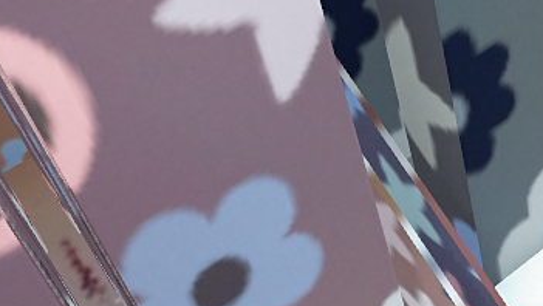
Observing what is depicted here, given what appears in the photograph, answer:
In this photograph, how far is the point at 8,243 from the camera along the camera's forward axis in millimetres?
73

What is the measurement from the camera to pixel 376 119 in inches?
4.17

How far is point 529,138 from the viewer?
0.352 feet

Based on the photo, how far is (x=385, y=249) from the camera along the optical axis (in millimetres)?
99

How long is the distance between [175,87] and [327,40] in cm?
1.7

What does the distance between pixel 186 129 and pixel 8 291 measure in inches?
0.83

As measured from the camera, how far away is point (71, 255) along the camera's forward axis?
0.486 ft

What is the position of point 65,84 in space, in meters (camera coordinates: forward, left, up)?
(0.069, 0.017, 0.006)

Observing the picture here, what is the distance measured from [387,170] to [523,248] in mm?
26

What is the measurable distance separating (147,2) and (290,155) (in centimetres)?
2.4

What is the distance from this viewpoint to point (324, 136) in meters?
0.086

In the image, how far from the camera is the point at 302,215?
0.089 metres

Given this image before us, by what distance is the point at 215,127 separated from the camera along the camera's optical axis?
7.8cm

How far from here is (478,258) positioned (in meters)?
0.114

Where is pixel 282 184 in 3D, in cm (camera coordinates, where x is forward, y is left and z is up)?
(8.6, -0.1, -0.3)

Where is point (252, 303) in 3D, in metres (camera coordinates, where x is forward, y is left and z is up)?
(0.091, 0.002, -0.017)
